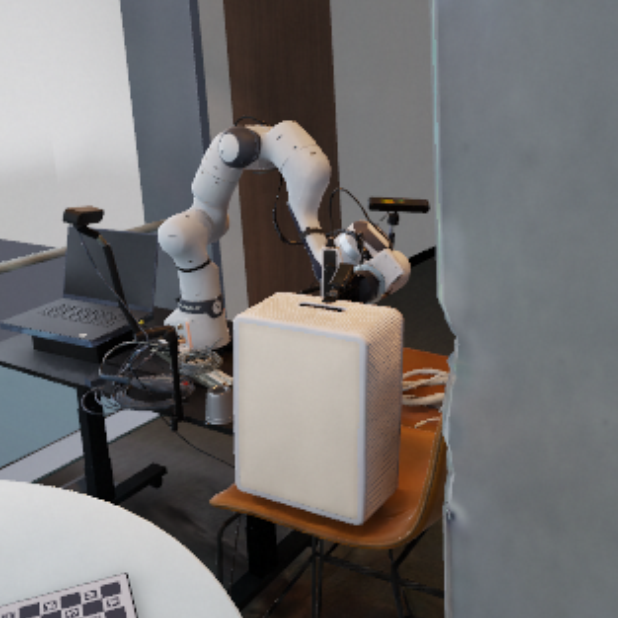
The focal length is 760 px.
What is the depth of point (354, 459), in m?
1.341
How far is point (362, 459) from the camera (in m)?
1.330
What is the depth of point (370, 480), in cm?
135.5
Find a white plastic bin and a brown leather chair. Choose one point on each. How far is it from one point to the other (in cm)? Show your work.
White plastic bin: at (316, 441), depth ≈ 137.1 cm
Brown leather chair: at (393, 532), depth ≈ 134.0 cm
Offset in the image plane ≈ 20.4 cm
Depth offset = 137.1 - 134.0 = 3.1 cm
Straight-line distance = √(offset in the image plane² + depth offset²) = √(20.4² + 3.1²) = 20.6 cm
